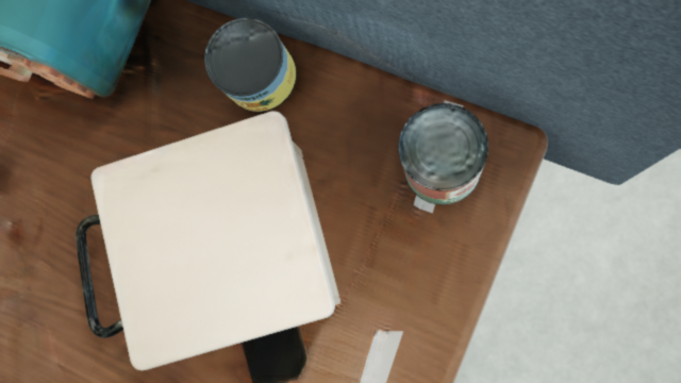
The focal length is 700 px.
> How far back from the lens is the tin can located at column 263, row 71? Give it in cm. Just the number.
55.3
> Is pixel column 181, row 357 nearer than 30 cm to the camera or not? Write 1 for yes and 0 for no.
0
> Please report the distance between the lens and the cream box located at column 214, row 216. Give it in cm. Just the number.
49.1
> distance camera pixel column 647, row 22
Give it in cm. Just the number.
32.9
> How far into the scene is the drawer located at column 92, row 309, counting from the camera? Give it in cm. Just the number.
56.0
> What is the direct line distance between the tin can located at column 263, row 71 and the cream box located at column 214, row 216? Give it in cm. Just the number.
13.1
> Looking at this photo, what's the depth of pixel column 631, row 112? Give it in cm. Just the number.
45.2
